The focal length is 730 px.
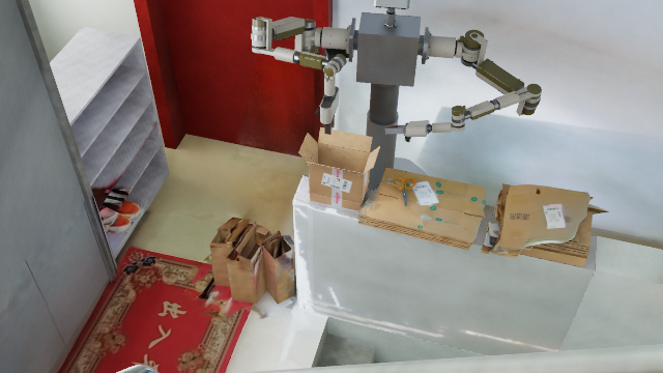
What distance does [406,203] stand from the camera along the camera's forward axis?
3.22 meters

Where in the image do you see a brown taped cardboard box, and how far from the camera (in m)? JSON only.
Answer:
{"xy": [327, 180], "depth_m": 3.190}

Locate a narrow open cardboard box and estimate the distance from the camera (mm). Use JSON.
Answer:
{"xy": [243, 284], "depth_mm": 3835}

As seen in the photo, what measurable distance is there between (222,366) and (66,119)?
4.698 feet

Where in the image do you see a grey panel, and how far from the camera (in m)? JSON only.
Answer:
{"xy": [103, 239], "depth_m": 3.789}

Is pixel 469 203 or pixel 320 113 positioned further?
pixel 469 203

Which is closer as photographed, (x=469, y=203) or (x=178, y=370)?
(x=469, y=203)

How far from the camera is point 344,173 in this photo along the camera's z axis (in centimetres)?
313.0

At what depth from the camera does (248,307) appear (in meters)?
3.93

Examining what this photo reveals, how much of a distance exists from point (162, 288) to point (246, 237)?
64.1 centimetres

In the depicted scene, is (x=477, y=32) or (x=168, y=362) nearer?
(x=477, y=32)

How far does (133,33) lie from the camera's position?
4.47 meters

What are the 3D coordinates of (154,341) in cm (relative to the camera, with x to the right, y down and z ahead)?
(-91.9, 80.6, 377.6)

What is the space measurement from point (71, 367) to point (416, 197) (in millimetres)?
1946

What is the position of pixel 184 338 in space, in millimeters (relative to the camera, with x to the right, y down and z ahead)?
(-766, 793, 3791)

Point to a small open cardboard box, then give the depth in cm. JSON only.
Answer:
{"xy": [283, 257], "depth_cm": 370.1}

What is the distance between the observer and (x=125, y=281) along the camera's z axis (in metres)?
4.04

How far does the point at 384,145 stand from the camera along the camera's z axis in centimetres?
363.5

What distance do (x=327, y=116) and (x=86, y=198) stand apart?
139.1cm

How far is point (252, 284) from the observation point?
382.3cm

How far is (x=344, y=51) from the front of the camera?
10.870ft
